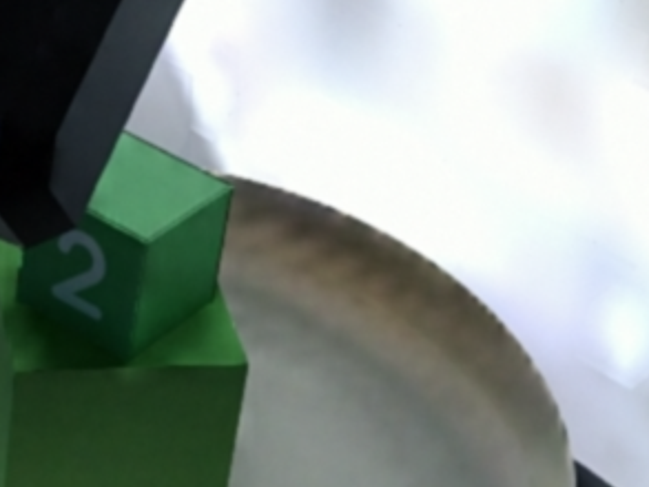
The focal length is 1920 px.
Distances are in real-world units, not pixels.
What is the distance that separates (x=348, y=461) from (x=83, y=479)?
7.8 centimetres

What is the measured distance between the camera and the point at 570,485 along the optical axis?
0.43 metres

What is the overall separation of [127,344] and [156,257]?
0.80 inches

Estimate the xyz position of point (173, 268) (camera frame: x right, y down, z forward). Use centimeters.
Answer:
(-3.1, 0.5, 39.3)

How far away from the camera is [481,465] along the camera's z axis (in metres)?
0.46

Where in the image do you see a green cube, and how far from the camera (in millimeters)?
(162,465), 410 millimeters

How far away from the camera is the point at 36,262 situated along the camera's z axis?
1.301 ft

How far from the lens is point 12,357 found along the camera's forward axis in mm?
388

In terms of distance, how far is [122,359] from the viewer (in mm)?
394

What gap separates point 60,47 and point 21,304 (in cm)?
15.5

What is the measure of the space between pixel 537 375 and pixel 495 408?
1.5cm

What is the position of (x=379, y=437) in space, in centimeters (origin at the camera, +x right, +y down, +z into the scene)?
(1.3, 4.7, 46.9)

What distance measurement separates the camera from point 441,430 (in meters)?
0.47

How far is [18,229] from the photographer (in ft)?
0.88

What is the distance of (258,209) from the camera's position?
1.674 ft
